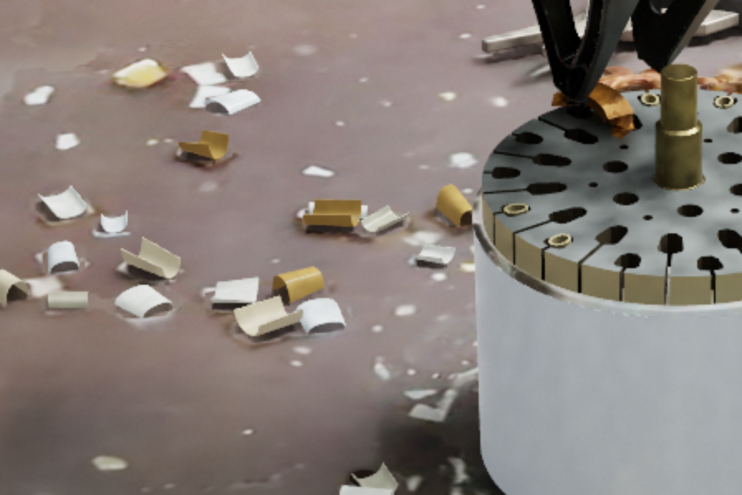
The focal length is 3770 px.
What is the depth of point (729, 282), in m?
1.15
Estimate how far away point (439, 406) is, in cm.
126.2
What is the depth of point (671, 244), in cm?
116.8
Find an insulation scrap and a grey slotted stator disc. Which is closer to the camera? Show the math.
Insulation scrap: pixel (350, 219), depth ≈ 137.4 cm
Grey slotted stator disc: pixel (557, 207), depth ≈ 118.2 cm
Depths: 118.2 < 137.4
Closer to the camera: grey slotted stator disc
